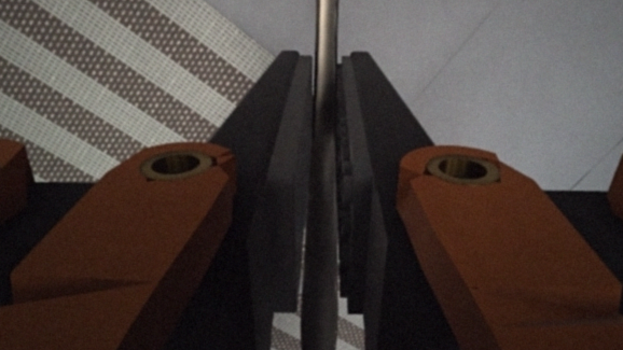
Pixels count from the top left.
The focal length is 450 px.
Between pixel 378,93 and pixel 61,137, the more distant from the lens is pixel 61,137.
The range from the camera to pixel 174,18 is 16.0 cm.
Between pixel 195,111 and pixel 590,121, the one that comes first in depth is pixel 195,111.
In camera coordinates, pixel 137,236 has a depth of 2.9 cm.
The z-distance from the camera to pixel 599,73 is 19.2 cm.
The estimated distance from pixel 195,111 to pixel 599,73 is 16.9 cm.
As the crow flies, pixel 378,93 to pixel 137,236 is 5.3 cm.
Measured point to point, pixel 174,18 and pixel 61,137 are 6.1 cm apart.
